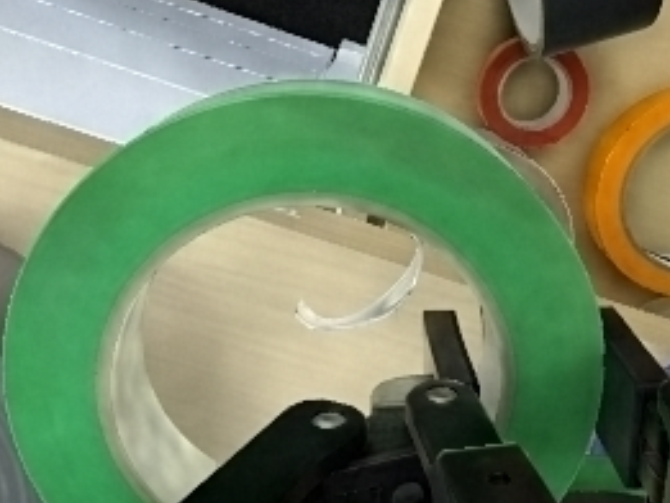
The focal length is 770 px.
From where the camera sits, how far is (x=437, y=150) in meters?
0.14

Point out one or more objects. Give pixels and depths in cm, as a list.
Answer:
- small red tape (548, 134): 36.8 cm
- large green tape (88, 245): 14.3 cm

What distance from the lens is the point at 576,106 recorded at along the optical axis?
0.36m

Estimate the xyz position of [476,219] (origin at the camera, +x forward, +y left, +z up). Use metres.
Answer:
(0.138, -0.026, 0.006)

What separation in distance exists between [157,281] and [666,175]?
272 millimetres

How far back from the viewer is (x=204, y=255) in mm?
253

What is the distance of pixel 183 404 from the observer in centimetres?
27.1

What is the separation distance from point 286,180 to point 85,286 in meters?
0.04

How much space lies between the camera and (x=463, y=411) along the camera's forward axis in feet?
0.38

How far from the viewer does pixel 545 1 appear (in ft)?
0.95

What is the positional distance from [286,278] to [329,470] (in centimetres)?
14.7

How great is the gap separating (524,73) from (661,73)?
2.70 inches

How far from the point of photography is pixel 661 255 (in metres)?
0.40

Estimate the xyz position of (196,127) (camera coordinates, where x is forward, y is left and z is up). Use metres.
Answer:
(0.136, 0.024, 0.022)

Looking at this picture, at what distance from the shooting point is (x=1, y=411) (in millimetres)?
219
